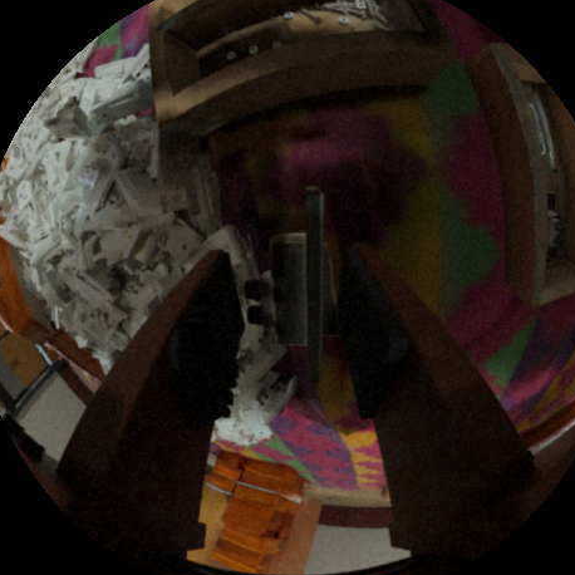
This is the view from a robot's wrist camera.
lens-to-pixel (311, 247) distance (centimeters) = 5.1
deeper object, the stacked orange box located at (273, 499) vs the white switch located at (299, 294) = stacked orange box
range to pixel (280, 401) (centimeters) = 18.2
farther object (pixel (520, 170) | pixel (275, 473)) = pixel (275, 473)
